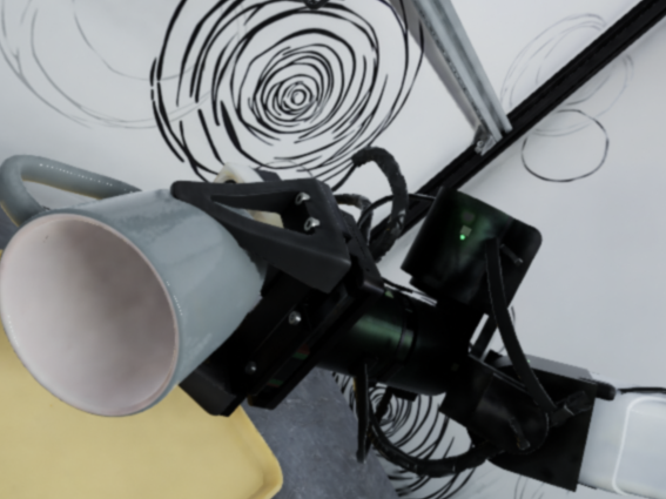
Along the viewing direction, how far away is the spot at x=499, y=451? Reply in plain English.
The camera is 11.5 in from the spot at x=499, y=451.
Calculate the distance from the gray mug located at x=122, y=262 to the spot at x=512, y=370. Reply in plain English.
I get 8.3 in.
what is the distance from camera to the spot at x=123, y=491 minus the distance to the spot at x=260, y=382
Reply in plain English.
Around 3.8 in, I think.
What's the range from the camera to the gray mug located at x=122, y=262? Reply in plain English.
10.9 in.
Compute the depth of the spot at x=512, y=370 in camera coordinates. Reply in plain English.
That's 11.8 in.
